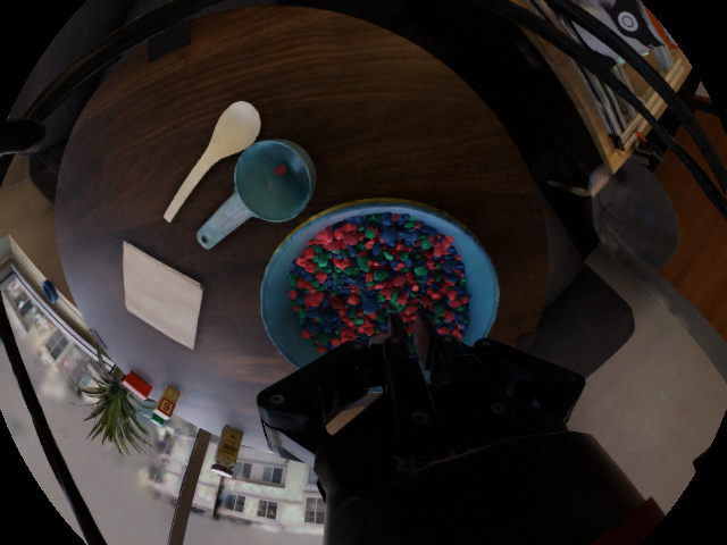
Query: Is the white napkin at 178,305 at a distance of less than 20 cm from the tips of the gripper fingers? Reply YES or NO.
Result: NO
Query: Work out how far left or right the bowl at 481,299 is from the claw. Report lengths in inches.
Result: Right by 2.5 in
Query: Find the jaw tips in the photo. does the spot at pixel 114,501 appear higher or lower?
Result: Lower
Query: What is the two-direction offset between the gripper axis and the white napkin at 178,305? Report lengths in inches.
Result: Left by 9.9 in, down by 1.1 in
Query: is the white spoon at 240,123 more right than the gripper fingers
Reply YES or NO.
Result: NO
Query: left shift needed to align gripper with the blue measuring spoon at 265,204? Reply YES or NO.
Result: YES
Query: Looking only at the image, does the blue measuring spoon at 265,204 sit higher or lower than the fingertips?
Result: Higher
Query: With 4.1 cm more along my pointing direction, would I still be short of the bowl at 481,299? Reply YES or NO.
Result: NO
